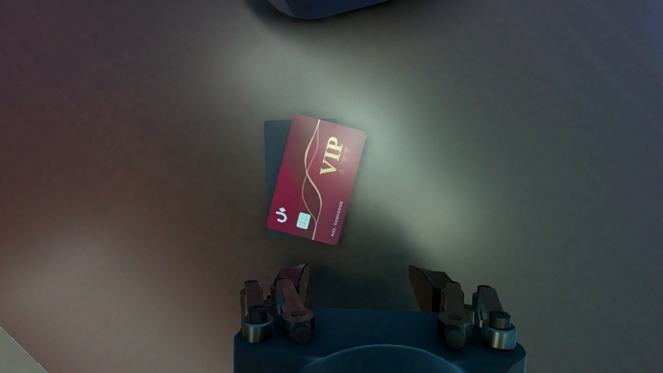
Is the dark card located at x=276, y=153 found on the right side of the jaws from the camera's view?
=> No
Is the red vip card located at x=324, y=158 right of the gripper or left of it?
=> Left
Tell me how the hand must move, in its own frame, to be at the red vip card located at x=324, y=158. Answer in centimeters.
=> 2.3 cm left, 7.0 cm up and 3.5 cm forward
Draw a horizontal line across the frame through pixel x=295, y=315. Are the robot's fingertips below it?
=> No
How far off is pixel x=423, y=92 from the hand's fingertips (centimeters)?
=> 13.2 cm
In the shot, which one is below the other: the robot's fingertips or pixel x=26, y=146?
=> The robot's fingertips
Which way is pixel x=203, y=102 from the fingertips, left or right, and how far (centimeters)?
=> 11.2 cm left
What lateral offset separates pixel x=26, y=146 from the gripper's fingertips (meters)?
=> 0.247 m left
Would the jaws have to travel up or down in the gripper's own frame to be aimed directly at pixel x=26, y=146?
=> Up
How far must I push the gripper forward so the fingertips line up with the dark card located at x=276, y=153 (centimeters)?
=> 3.8 cm
